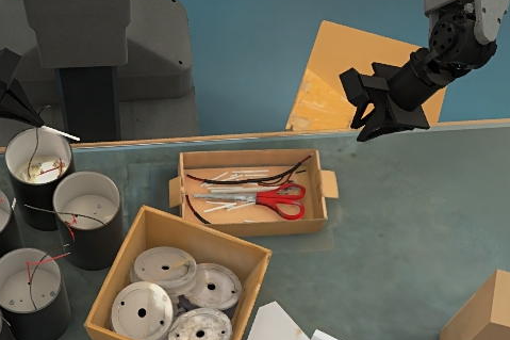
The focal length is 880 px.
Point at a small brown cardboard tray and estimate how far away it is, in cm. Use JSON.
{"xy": [274, 224], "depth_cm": 137.1}
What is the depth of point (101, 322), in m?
1.248
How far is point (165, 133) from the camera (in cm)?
211.2
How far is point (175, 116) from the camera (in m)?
2.134
